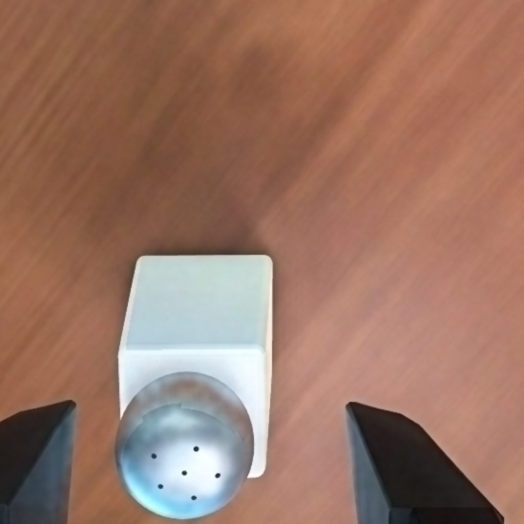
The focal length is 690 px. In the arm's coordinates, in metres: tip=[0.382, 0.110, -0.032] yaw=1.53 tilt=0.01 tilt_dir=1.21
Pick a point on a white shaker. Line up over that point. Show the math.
White shaker: pixel (224, 331)
Where the gripper would land: (213, 438)
Offset right in the image ≈ 0.002 m
Offset up in the image ≈ 0.019 m
Image right, in the arm's axes = (cos(yaw), sin(yaw)) = (cos(1.53), sin(1.53)) = (0.041, 0.999)
Image up, in the arm's axes = (-sin(yaw), cos(yaw)) = (-0.999, 0.041)
Move = offset right * image right + offset up * image up = 0.002 * (0.041, 0.999) + 0.019 * (-0.999, 0.041) = (-0.019, 0.003) m
New position = tip + move = (0.382, 0.110) + (-0.019, 0.003) = (0.363, 0.113) m
Length of the move = sqrt((-0.019)^2 + 0.003^2) = 0.019 m
Lined up already (within 0.02 m)? 0.019 < 0.02, so yes
